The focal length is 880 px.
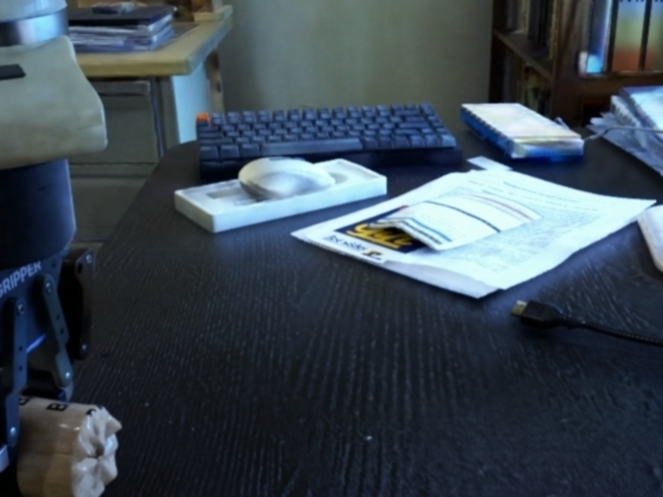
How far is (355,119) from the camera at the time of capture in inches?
42.71

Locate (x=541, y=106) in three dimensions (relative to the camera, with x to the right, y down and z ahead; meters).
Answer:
(0.480, -0.325, 2.023)

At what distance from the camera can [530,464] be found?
0.487 m

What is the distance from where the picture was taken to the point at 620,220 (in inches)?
32.58

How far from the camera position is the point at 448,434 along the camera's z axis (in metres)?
0.516

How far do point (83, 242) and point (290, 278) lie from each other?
4.071 ft

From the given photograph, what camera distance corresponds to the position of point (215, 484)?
475 millimetres

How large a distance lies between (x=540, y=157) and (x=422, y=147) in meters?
0.140

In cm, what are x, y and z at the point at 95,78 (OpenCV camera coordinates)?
(-47.4, -34.2, 176.3)

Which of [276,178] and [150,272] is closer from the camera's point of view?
[150,272]

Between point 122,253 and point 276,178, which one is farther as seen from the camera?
point 276,178

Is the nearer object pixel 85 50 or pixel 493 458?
pixel 493 458

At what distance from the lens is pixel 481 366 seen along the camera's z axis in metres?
0.591

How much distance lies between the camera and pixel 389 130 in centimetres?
106.5

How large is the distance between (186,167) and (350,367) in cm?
53.5

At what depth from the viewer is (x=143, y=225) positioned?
868 millimetres

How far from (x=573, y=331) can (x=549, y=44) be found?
1.472 m
